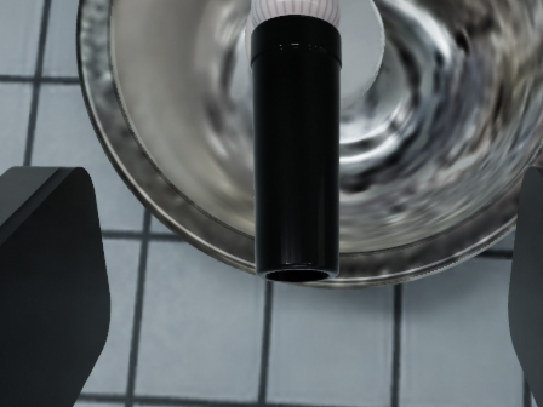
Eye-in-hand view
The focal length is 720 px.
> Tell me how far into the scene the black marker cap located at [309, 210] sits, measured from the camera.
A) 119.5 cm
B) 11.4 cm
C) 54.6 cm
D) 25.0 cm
B) 11.4 cm
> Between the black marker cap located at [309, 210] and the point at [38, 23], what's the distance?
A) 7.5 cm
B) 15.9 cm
B) 15.9 cm
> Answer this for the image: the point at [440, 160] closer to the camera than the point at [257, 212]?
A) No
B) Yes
A) No
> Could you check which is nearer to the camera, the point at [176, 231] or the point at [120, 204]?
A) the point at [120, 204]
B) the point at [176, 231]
B) the point at [176, 231]
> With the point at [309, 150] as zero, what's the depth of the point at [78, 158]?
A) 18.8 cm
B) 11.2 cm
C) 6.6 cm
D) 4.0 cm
B) 11.2 cm
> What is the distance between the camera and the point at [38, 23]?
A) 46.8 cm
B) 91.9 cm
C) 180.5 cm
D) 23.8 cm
D) 23.8 cm
